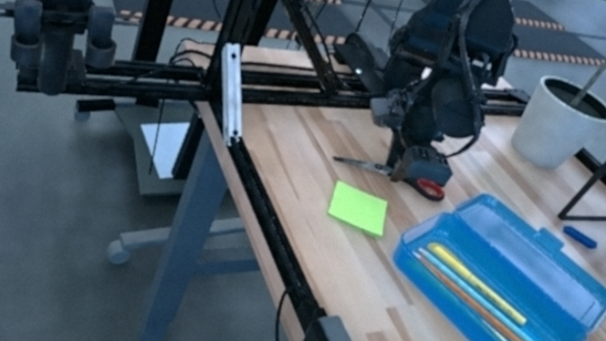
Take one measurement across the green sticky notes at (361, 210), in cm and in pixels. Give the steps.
Actual span ≈ 7.6 cm
Opposite edges: (331, 198), (383, 220)
Apparent span = sqrt((383 - 331)^2 + (220 - 198)^2) = 56 px
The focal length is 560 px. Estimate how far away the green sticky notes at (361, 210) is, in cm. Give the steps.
Distance from the camera = focal length * actual span / apparent span = 560 * 7.6 / 56 = 76.0 cm
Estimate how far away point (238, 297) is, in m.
1.61
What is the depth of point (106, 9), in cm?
55.6
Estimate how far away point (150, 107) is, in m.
2.08
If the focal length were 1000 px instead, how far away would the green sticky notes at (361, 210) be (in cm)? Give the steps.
Distance from the camera = focal length * actual span / apparent span = 1000 * 7.6 / 56 = 135.7 cm
